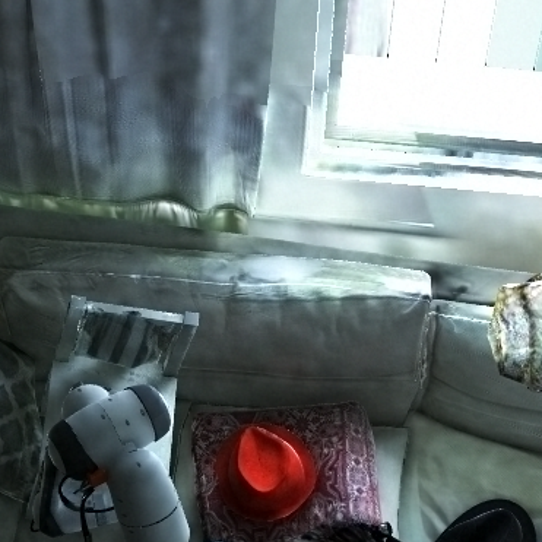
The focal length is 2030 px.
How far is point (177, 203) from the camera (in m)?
4.660
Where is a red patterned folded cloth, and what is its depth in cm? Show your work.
Position in the image: (351, 469)
Opposite edges: (195, 499), (378, 486)
Apparent size = sqrt((378 - 195)^2 + (499 - 486)^2) = 183 px
Real size: about 39.5 cm
Depth = focal length * real size / apparent size = 2030 * 39.5 / 183 = 438.2 cm
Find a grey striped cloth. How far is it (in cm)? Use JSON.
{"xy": [120, 341], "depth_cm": 418.6}
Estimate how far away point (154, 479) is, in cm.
341.7
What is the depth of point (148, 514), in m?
3.426
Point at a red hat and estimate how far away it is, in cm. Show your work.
Position in the image: (254, 472)
Opposite edges: (219, 484), (312, 458)
Apparent size = sqrt((312 - 219)^2 + (484 - 458)^2) = 97 px
Real size: about 21.0 cm
Depth = focal length * real size / apparent size = 2030 * 21.0 / 97 = 439.5 cm
